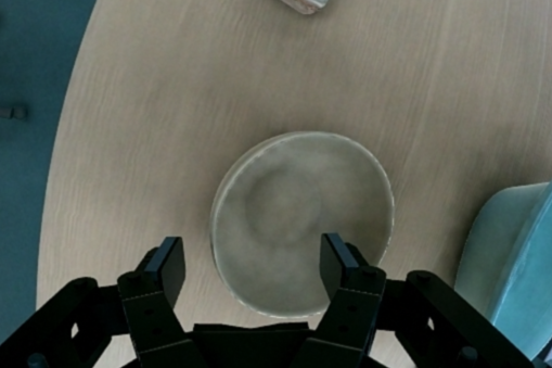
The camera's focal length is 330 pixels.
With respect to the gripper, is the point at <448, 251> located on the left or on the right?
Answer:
right
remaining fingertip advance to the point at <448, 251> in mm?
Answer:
103
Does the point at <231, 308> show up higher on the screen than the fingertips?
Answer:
no
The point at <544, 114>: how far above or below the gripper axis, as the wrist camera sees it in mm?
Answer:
up: 89
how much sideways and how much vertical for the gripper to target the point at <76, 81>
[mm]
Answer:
left: 99, up: 85
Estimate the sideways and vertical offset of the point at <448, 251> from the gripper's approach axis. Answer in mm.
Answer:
right: 179, down: 49
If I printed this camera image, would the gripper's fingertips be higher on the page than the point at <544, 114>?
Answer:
no
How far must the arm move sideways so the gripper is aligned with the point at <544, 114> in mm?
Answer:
right: 325
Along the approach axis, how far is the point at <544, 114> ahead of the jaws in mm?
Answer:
138
